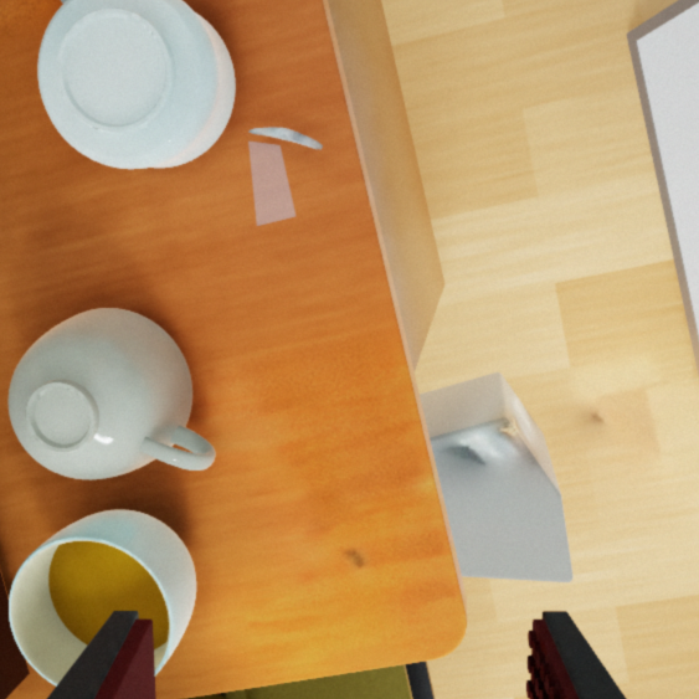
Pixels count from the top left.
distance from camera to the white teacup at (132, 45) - 11.5 inches.
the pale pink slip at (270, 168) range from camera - 12.9 inches.
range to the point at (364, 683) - 34.9 inches.
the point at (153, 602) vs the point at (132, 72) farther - The point at (153, 602).
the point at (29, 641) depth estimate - 12.9 inches.
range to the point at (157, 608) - 13.5 inches.
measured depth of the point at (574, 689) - 5.6 inches.
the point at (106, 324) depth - 12.9 inches.
